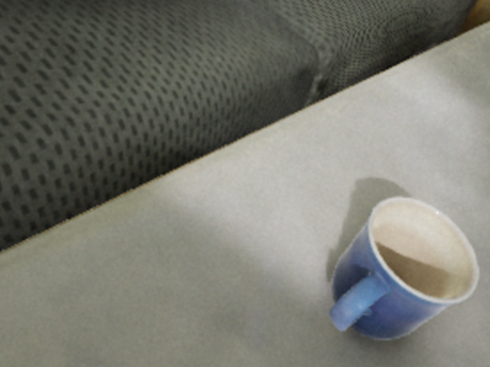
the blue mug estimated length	0.083 m
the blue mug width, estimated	0.056 m
